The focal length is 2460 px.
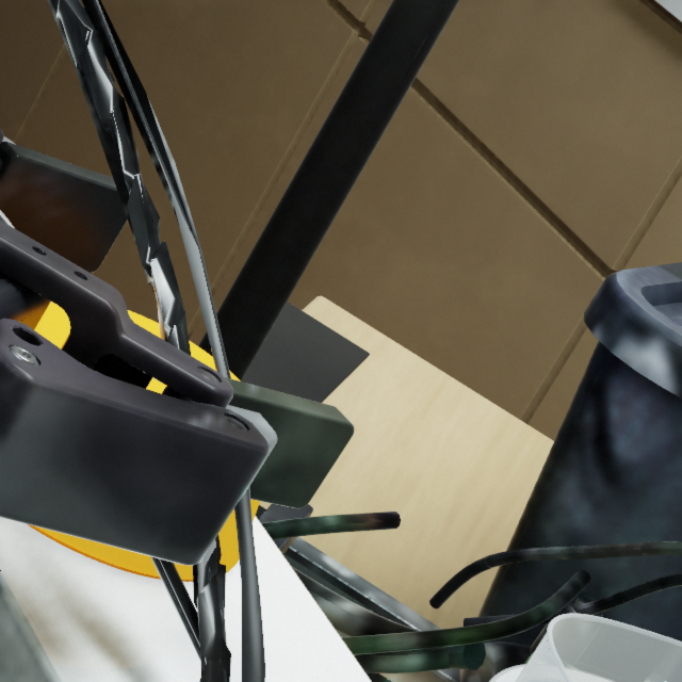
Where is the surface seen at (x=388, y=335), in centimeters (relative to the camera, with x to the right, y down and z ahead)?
(4.1, -0.5, 212.8)

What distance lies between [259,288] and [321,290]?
1.217 metres

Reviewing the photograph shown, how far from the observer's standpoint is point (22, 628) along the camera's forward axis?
468 mm

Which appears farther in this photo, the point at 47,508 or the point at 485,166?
the point at 485,166

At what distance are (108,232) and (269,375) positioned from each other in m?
0.667

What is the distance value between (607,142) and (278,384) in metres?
0.807

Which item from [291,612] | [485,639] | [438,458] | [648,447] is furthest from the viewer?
[438,458]

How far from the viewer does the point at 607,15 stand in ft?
6.560

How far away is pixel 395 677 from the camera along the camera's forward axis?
0.948m

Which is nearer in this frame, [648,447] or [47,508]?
[47,508]

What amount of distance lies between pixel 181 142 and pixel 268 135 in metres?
0.145

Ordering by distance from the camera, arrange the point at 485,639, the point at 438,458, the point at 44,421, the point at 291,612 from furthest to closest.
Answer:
the point at 438,458, the point at 485,639, the point at 291,612, the point at 44,421

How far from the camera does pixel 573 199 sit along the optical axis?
198.2cm

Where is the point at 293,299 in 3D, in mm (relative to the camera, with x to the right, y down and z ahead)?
(-43, -38, 2247)

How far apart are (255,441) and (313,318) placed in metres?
0.885

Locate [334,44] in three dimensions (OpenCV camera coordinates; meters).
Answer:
(-0.006, -0.276, 2.286)

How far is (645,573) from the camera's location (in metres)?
0.955

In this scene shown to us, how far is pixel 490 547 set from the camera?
1.178 m

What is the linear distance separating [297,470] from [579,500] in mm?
472

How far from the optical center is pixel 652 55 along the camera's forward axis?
6.390ft

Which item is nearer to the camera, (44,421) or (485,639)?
(44,421)

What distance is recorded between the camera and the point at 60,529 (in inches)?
16.89

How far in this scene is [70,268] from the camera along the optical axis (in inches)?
18.07
